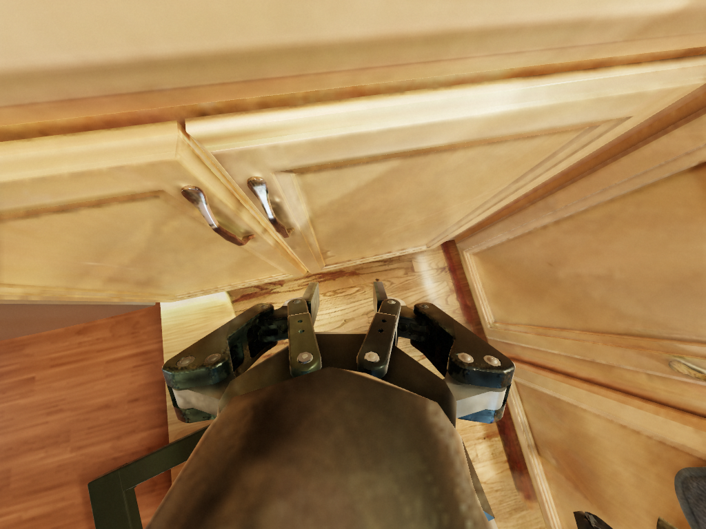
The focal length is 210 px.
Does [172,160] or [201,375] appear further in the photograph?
[172,160]

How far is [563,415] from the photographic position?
47.9 cm

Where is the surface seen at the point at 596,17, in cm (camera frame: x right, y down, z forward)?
(13.2, -13.5, 11.6)

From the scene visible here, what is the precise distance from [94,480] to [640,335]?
1270mm

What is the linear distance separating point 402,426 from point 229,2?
149mm

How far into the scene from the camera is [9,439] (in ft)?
2.163

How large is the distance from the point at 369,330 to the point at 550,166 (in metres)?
0.368

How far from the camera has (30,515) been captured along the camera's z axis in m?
0.627

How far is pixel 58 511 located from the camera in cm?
63.3

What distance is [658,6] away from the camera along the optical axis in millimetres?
117

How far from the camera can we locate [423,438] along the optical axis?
0.130 feet

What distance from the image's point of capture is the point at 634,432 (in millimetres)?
359

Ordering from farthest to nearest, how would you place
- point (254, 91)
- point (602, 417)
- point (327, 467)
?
point (602, 417)
point (254, 91)
point (327, 467)

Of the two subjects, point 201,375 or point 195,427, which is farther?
point 195,427

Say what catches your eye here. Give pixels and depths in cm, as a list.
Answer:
- cabinet door [387,191]: 27.3 cm

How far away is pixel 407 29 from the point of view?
0.102 meters

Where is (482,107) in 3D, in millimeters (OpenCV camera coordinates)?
(98, -119, 161)

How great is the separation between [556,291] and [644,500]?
0.367 meters
